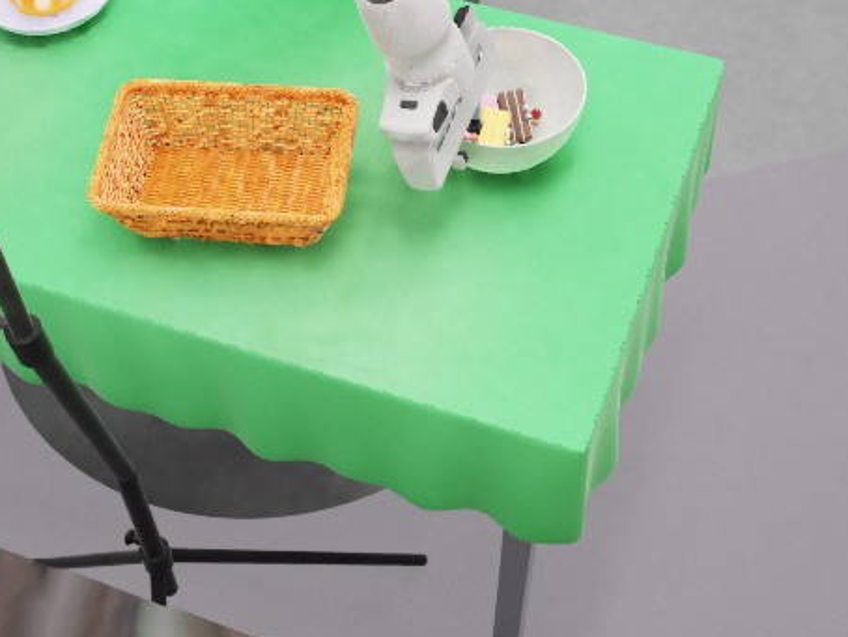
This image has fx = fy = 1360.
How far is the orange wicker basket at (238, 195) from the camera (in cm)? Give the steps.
Physical span ≈ 30.1 cm
Opposite edges: (99, 154), (348, 169)
Apparent span = √((348 − 99)² + (169 − 154)²) = 249 px
Depth = focal length × physical span ÷ apparent span = 1360 × 30.1 ÷ 249 = 164.4 cm
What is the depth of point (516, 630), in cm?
203.0
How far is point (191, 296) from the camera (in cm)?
161.6
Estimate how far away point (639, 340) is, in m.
1.66
